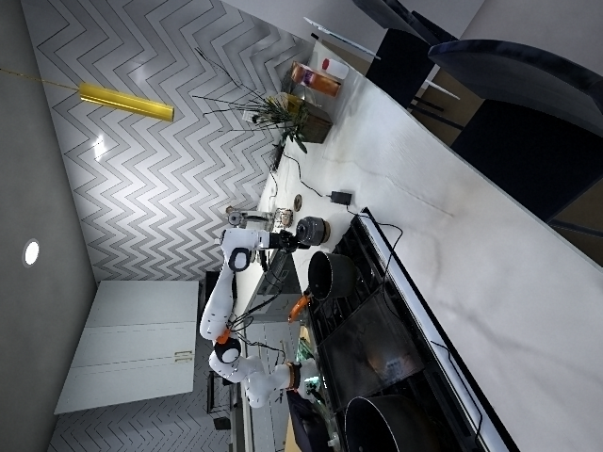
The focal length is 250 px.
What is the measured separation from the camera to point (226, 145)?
1.783 metres

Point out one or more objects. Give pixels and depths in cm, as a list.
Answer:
- stove grate (349, 247): 90.6 cm
- griddle plate (354, 353): 82.6 cm
- potted plant (311, 118): 110.6 cm
- black pot (327, 281): 95.1 cm

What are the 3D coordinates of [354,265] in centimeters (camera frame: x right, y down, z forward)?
(18.7, 13.7, 86.5)

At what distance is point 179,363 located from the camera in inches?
89.27

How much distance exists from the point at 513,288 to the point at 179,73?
1.758 meters

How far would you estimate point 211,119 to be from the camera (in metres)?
1.630

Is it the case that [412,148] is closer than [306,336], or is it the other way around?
[412,148]

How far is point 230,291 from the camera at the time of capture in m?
1.090

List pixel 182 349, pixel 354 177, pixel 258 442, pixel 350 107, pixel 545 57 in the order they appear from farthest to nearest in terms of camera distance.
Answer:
pixel 182 349 > pixel 258 442 > pixel 350 107 > pixel 354 177 > pixel 545 57

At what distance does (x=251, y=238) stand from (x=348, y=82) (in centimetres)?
80.2

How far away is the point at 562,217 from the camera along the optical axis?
42.95 inches

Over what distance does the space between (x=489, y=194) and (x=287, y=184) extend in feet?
4.014

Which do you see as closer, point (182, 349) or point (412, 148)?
point (412, 148)

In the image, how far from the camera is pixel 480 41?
0.543 m

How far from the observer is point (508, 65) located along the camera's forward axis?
20.75 inches

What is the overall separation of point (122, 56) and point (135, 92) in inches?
6.91

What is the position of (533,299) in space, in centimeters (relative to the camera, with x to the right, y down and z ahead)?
(41.9, 13.3, 44.6)

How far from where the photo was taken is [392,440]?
25.47 inches
